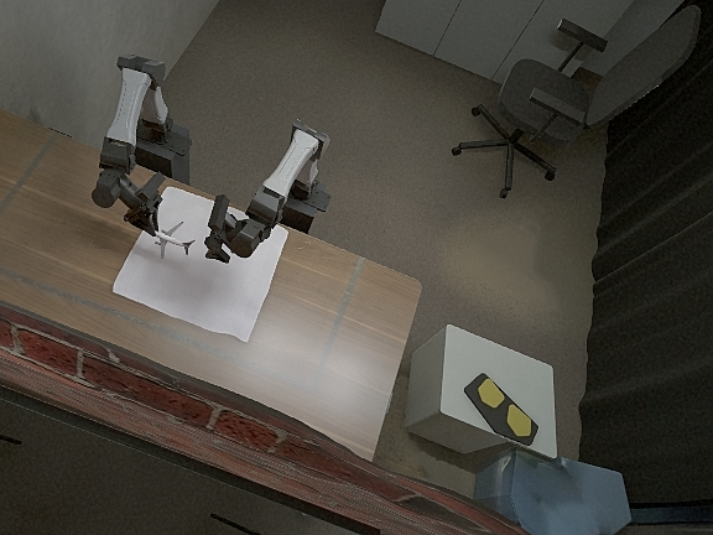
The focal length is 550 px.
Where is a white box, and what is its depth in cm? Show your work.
Pixel: (438, 408)
Endpoints: (408, 384), (554, 398)
Size in the image = sqrt((554 - 408)**2 + (398 - 384)**2) = 147 px
Physical size ~ 61.0 cm
Distance from the camera = focal length * physical size / size in the image = 550 * 61.0 / 147 = 228.2 cm
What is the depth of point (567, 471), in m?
2.130
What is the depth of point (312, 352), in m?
1.599
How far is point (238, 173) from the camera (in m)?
2.843
